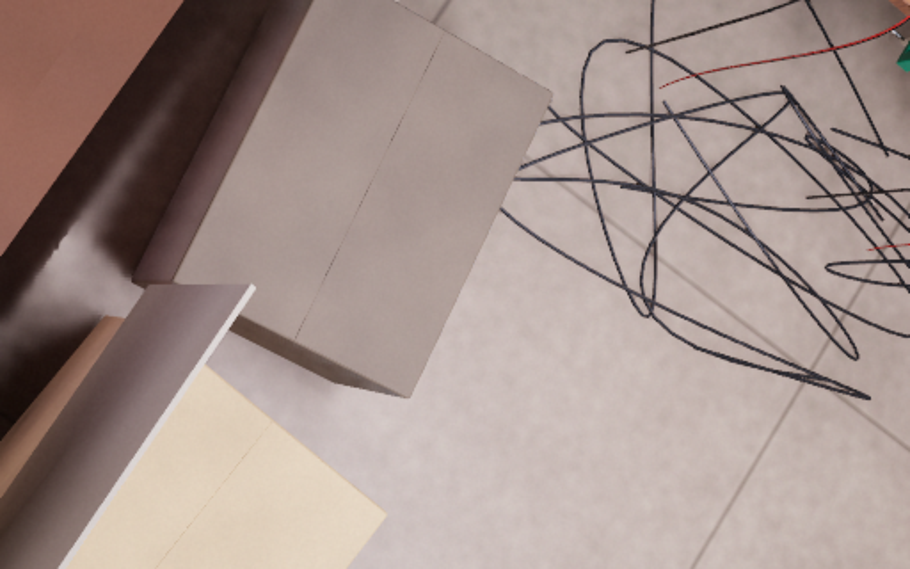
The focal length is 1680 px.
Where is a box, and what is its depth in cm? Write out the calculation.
Position in the image: (379, 157)
Edge pixels: (266, 348), (428, 21)
Size in pixels = √((428 − 266)² + (348 − 21)²) = 365 px
Real size ≈ 53.3 cm
Depth = focal length × real size ÷ size in pixels = 1680 × 53.3 ÷ 365 = 245.3 cm
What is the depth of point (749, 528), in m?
3.038
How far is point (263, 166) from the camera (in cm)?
232.7
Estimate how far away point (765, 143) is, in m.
3.049
